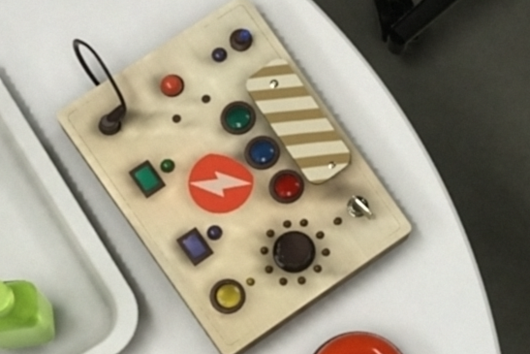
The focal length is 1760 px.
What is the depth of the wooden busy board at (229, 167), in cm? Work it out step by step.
Actual size ≈ 19.7 cm
Edge pixels: (149, 52), (321, 298)
Size in the image = √((321 - 149)² + (298 - 52)²) = 300 px
Depth = focal length · actual size / size in the image = 1760 · 19.7 / 300 = 115.6 cm
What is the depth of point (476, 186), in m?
1.934
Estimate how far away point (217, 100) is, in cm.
114.7
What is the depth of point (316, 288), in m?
1.128
